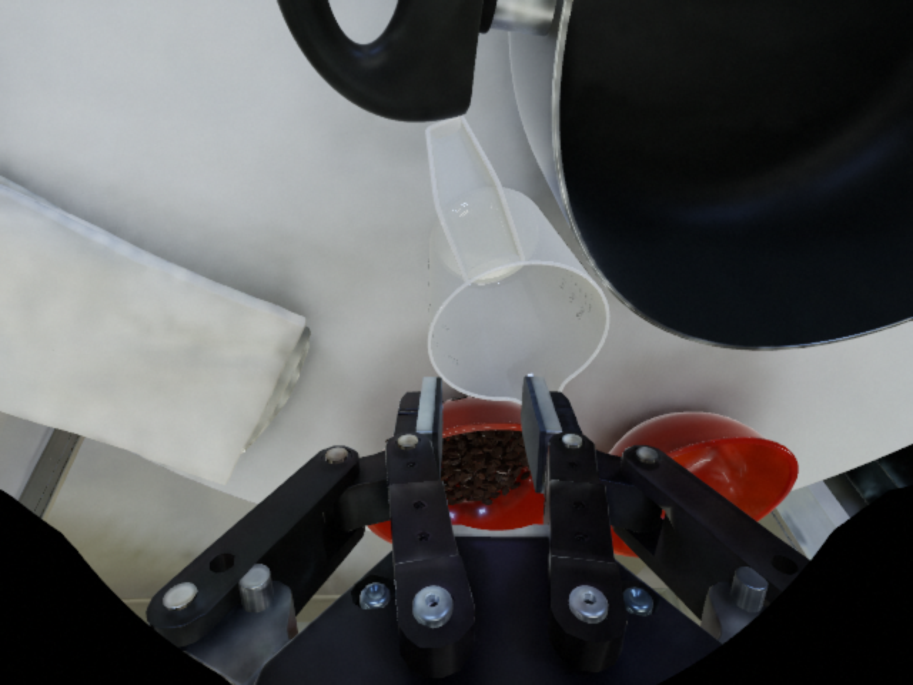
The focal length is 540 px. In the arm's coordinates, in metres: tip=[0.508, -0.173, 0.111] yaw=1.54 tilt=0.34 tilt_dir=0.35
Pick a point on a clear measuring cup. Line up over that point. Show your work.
Clear measuring cup: at (478, 340)
Spot straight below the gripper: (441, 212)
Offset right in the picture ≈ 0.015 m
Offset up in the picture ≈ -0.054 m
Picture right, in the arm's axes = (cos(yaw), sin(yaw)) = (cos(1.54), sin(1.54)) = (0.031, 1.000)
Picture up, in the arm's axes = (-sin(yaw), cos(yaw)) = (-1.000, 0.031)
Move = offset right × picture right + offset up × picture up = 0.015 × (0.031, 1.000) + (-0.054) × (-1.000, 0.031) = (0.054, 0.013) m
Target = tip + move = (0.508, -0.173) + (0.054, 0.013) = (0.562, -0.160) m
Distance to move = √(0.054² + 0.013²) = 0.056 m
Lined up already (within 0.02 m)? 0.056 ≥ 0.02, so no
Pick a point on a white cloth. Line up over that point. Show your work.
White cloth: at (201, 394)
Spot straight below the gripper: (441, 212)
Offset right in the picture ≈ -0.145 m
Offset up in the picture ≈ -0.096 m
Picture right, in the arm's axes = (cos(yaw), sin(yaw)) = (cos(1.54), sin(1.54)) = (0.031, 1.000)
Picture up, in the arm's axes = (-sin(yaw), cos(yaw)) = (-1.000, 0.031)
Move = offset right × picture right + offset up × picture up = -0.145 × (0.031, 1.000) + (-0.096) × (-1.000, 0.031) = (0.092, -0.148) m
Target = tip + move = (0.508, -0.173) + (0.092, -0.148) = (0.600, -0.321) m
Distance to move = √(0.092² + (-0.148)²) = 0.174 m
Lined up already (within 0.02 m)? 0.174 ≥ 0.02, so no
